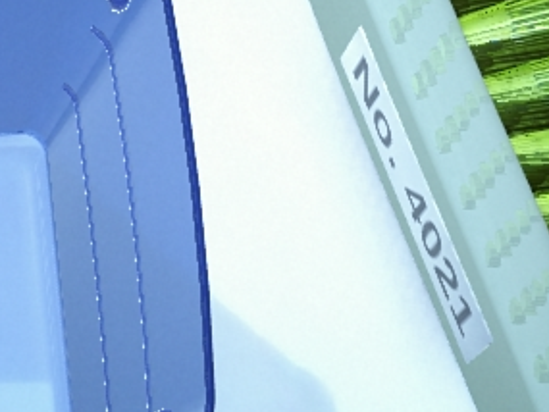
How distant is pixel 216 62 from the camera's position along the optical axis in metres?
0.386

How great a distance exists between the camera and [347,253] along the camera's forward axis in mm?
381

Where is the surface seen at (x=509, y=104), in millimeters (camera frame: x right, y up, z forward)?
(31, 13, 364)

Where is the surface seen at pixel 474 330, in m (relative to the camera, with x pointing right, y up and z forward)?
(0.026, -0.016, 0.361)

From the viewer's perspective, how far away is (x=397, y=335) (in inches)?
14.92

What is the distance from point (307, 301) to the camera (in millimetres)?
379

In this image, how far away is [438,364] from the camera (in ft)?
1.242

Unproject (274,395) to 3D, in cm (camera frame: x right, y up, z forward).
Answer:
(0.0, -2.6, 37.5)

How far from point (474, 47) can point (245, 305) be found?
0.047 meters

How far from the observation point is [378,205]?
383 millimetres

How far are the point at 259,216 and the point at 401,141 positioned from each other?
2.7 centimetres

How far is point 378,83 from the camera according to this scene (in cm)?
36.5

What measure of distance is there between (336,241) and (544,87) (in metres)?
0.040

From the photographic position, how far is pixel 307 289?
14.93 inches

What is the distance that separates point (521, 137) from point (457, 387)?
40mm

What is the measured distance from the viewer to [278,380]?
1.233ft
